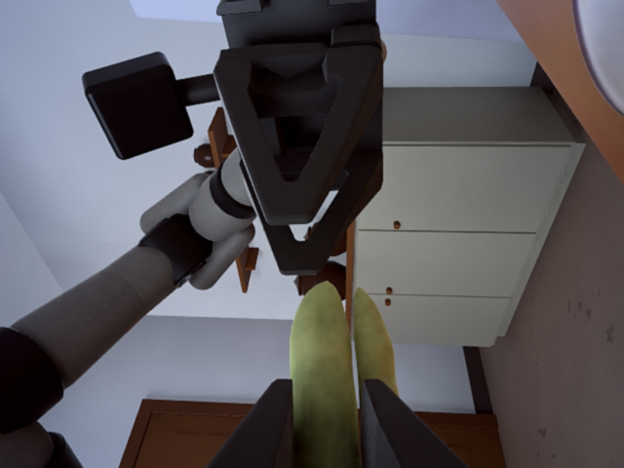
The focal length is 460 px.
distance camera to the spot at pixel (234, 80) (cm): 17.9
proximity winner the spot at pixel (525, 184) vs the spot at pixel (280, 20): spot at pixel (280, 20)
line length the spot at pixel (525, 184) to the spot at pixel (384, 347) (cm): 189.5
